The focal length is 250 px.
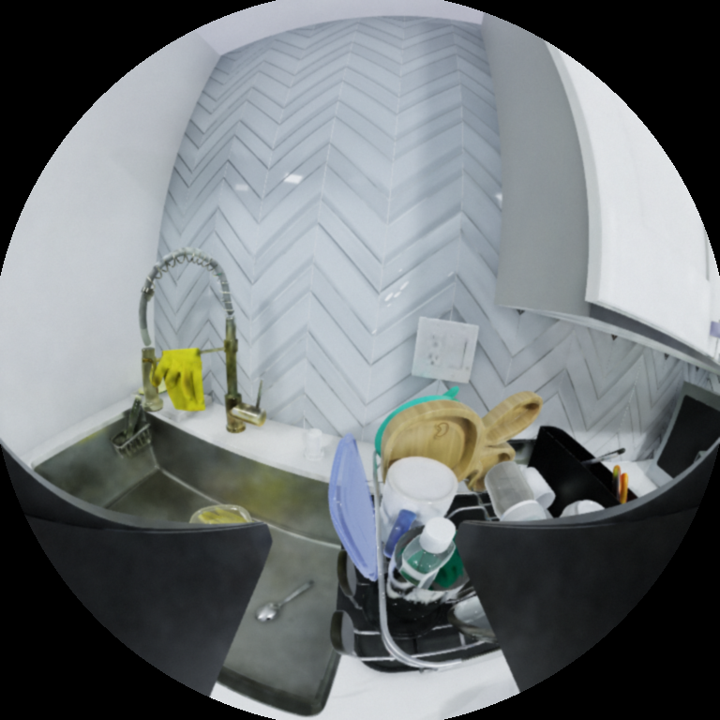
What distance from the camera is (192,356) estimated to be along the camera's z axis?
420 millimetres

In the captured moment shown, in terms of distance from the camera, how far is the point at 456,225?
43.0 cm

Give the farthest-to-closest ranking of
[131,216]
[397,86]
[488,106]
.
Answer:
[131,216] > [397,86] > [488,106]

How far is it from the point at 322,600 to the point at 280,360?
1.805 feet

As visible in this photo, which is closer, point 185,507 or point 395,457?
point 395,457

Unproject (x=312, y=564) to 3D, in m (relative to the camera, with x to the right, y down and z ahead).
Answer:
(-0.108, 0.466, 0.442)

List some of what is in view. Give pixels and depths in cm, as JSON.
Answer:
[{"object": "yellow rubber glove", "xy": [173, 369], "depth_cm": 38.7}, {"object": "blue lunchbox lid", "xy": [345, 475], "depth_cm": 19.5}, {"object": "faucet hose", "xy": [170, 256], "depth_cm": 33.7}, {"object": "sink caddy", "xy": [119, 441], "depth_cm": 46.4}]

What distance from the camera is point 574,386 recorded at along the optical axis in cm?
44.8

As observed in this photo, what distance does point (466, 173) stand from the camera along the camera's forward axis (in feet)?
1.294

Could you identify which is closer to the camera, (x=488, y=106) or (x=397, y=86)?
(x=488, y=106)

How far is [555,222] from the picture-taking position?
0.209 meters

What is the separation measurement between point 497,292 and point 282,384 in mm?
513

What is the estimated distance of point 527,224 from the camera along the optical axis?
288 millimetres

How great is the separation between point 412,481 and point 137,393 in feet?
2.687

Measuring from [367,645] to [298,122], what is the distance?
946 mm

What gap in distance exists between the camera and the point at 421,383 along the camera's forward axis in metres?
0.522

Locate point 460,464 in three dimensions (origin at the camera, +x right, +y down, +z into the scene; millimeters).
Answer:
(147, 153, 331)

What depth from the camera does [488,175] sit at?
38.4 centimetres
